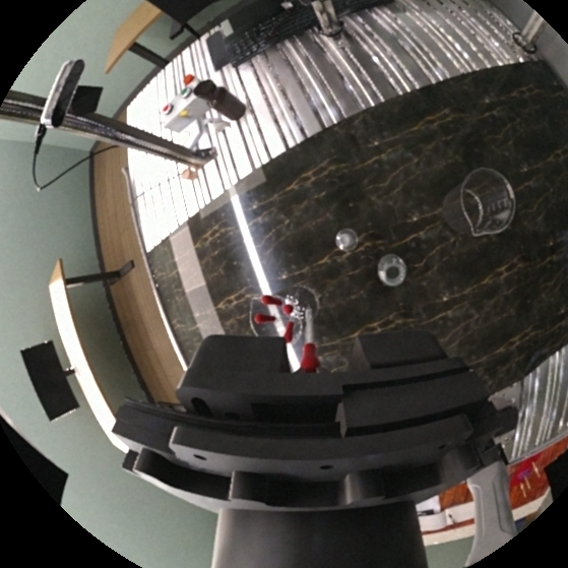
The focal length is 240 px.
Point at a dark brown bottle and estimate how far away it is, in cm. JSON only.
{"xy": [227, 109], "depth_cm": 38.7}
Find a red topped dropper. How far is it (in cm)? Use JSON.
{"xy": [307, 361], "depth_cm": 14.2}
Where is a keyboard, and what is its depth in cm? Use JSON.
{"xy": [299, 17], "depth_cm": 34.2}
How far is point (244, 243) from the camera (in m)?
0.463
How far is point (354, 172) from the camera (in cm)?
38.1
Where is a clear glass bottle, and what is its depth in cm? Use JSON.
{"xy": [396, 273], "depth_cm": 35.0}
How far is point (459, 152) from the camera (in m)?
0.317
